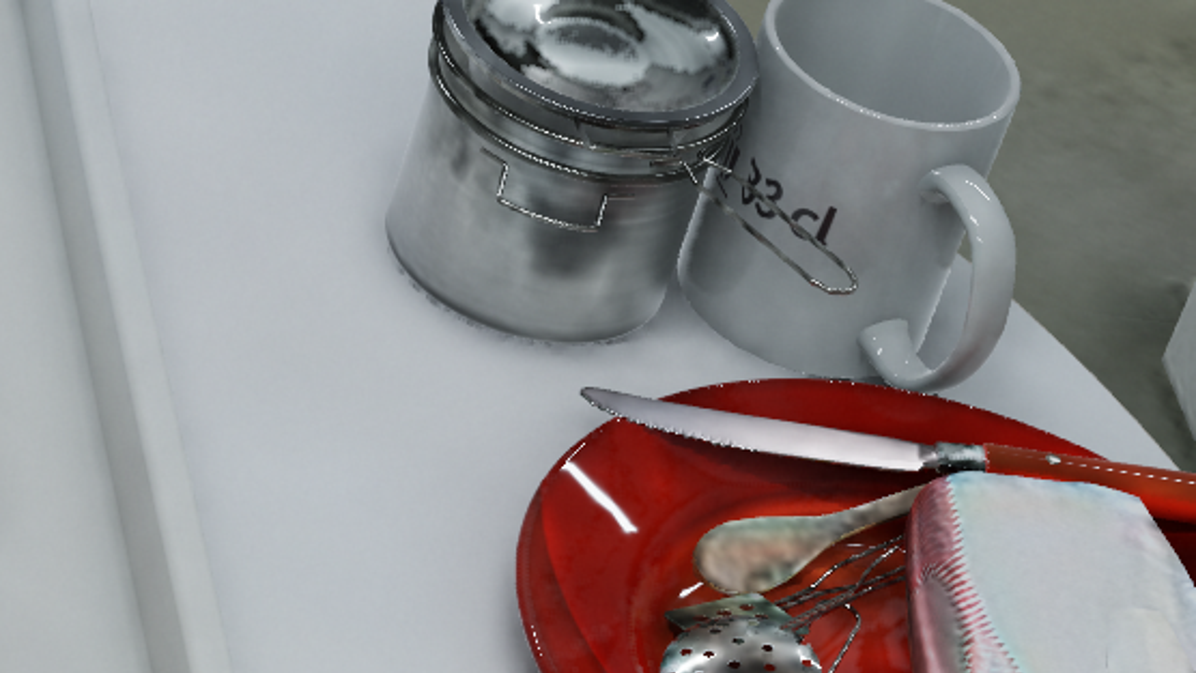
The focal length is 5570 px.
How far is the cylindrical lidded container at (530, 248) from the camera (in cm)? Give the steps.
Physical size: about 9.2 cm
Edge pixels: (404, 153), (666, 291)
Apparent size = sqrt((666 - 404)^2 + (291 - 153)^2) = 296 px
Depth = focal length * physical size / apparent size = 5570 * 9.2 / 296 = 173.1 cm
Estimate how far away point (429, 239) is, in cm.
170.7
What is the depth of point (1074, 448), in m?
1.69
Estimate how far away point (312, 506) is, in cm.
162.3
